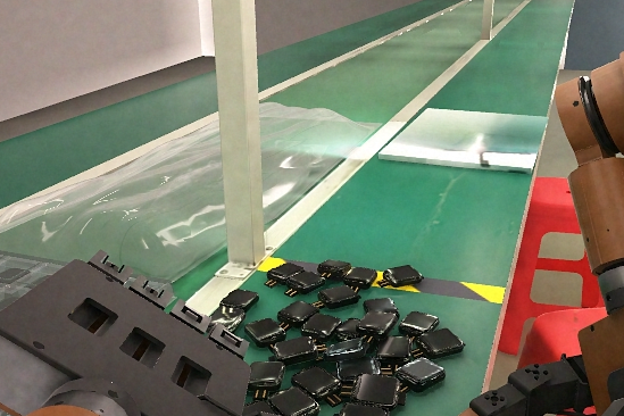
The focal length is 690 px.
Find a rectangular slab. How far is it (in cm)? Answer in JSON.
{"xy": [479, 131], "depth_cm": 145.3}
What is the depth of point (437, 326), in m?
0.721
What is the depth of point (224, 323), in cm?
71.4
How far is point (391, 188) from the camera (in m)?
1.154
